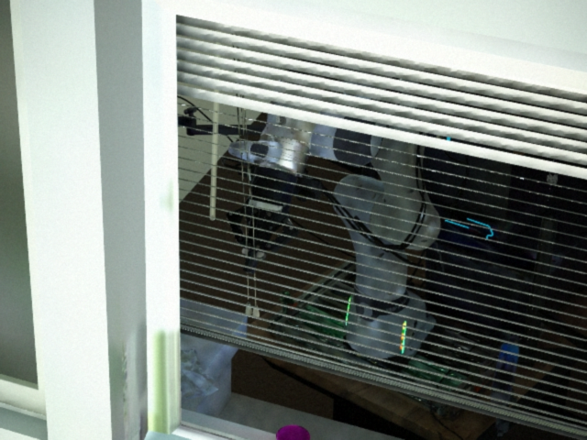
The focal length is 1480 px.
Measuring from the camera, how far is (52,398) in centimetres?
254.7

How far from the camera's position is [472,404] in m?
2.351

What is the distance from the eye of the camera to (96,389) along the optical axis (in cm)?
249.9

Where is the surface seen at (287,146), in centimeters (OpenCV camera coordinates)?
(-1.0, -12.4, 247.8)

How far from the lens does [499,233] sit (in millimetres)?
3341

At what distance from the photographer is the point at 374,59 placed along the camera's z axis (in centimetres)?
213.1

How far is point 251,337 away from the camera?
3401mm

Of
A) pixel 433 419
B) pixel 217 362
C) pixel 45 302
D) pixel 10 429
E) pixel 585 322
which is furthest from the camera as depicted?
pixel 585 322

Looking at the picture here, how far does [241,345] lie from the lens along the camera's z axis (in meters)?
2.472

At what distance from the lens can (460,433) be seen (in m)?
3.138

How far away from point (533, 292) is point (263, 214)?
94.8 cm

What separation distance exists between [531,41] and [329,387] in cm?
152.9

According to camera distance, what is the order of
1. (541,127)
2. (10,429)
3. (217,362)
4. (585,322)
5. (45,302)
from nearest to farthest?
(541,127) < (45,302) < (10,429) < (217,362) < (585,322)

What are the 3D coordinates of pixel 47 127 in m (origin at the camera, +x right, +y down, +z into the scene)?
(-0.378, -0.141, 2.267)

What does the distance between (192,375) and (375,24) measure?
1.103 metres

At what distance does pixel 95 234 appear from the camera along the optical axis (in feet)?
7.666

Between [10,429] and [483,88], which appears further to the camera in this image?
[10,429]

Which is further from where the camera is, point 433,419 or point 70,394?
point 433,419

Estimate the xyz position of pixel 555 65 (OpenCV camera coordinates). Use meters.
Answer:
(0.338, -0.199, 1.905)

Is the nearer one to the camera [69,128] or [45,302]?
[69,128]

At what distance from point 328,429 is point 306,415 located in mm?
63

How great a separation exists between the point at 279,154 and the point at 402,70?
41.2 cm

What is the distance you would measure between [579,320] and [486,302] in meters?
0.262
